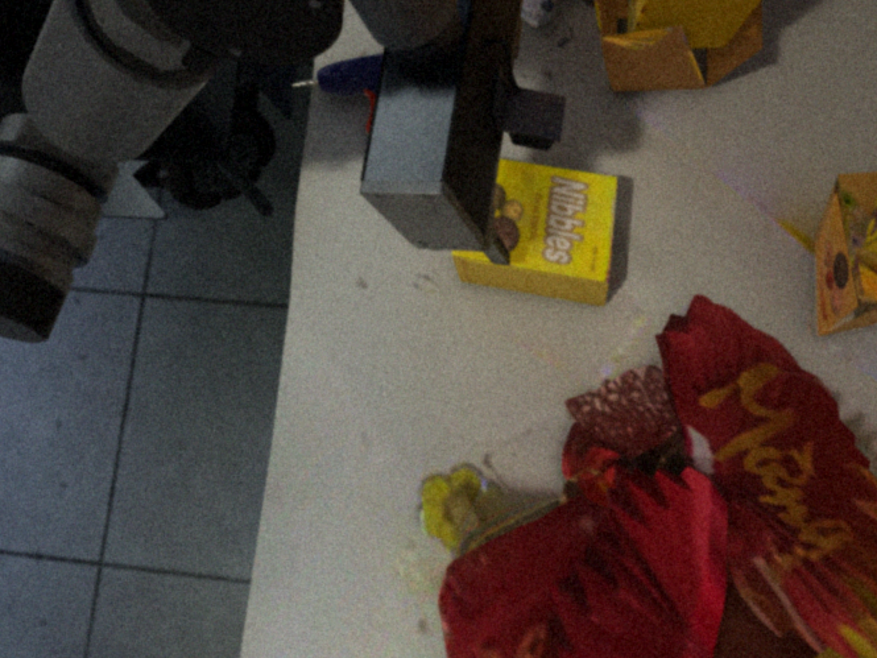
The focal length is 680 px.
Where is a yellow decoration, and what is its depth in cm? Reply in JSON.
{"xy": [447, 500], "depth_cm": 53.9}
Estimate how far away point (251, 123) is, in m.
0.93
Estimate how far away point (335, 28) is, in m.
0.19
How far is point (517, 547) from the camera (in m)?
0.47
